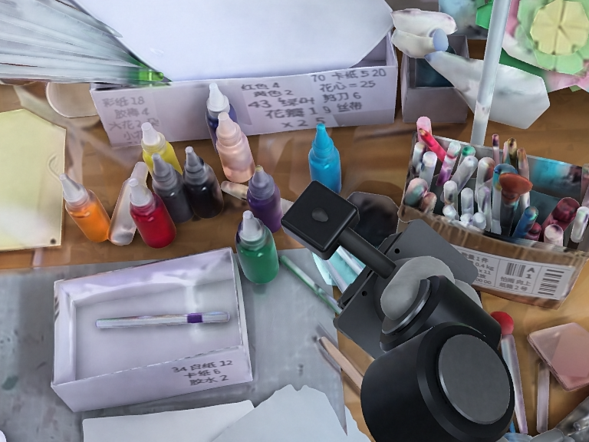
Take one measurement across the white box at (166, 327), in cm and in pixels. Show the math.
Physical size ≈ 17.6 cm
Edge pixels: (52, 350), (244, 313)
Size in the image = √((244 - 52)² + (350 - 313)²) = 196 px
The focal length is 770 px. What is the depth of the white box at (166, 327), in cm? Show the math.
Distance from the camera = focal length × physical size / size in the image = 770 × 17.6 / 196 = 69.1 cm
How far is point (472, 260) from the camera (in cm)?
69.8
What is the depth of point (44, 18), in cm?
77.0
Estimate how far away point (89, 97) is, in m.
0.90
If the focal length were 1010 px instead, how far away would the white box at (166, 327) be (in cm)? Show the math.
Distance from the camera = focal length × physical size / size in the image = 1010 × 17.6 / 196 = 90.7 cm
